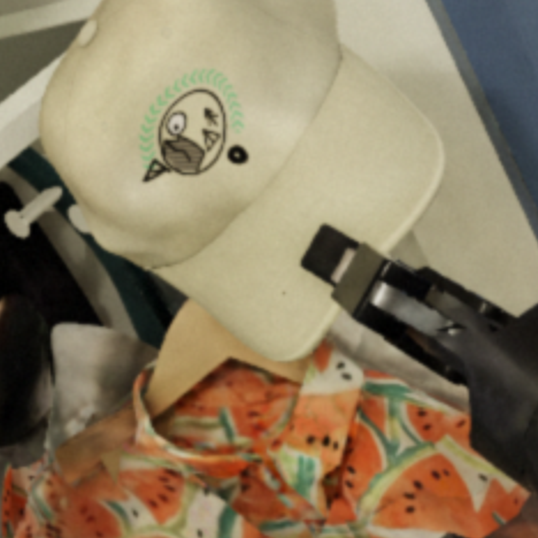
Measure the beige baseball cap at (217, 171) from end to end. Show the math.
Real size: about 15.9 cm
Edges: (149, 270), (335, 2)
Size in the image = sqrt((335 - 149)^2 + (270 - 2)^2) = 326 px
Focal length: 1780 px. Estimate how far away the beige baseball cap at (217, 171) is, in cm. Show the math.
Depth = focal length * real size / size in the image = 1780 * 15.9 / 326 = 86.8 cm
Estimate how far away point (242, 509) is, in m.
1.194
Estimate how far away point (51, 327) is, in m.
1.289
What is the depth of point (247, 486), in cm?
118.4
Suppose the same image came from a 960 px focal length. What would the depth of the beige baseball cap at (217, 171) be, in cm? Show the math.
Depth = focal length * real size / size in the image = 960 * 15.9 / 326 = 46.8 cm
